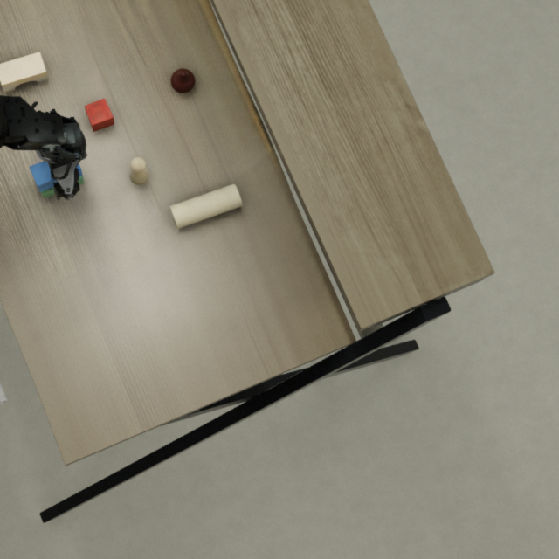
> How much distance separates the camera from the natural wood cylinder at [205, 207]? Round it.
1.7 meters
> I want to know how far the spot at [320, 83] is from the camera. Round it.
1.6 meters
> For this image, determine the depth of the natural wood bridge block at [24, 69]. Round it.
1.7 meters
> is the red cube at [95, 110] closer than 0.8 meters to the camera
Nope
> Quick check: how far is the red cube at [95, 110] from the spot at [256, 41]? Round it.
0.2 meters
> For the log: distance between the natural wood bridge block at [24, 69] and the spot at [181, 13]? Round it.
0.2 meters
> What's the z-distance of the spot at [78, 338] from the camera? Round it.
1.7 meters
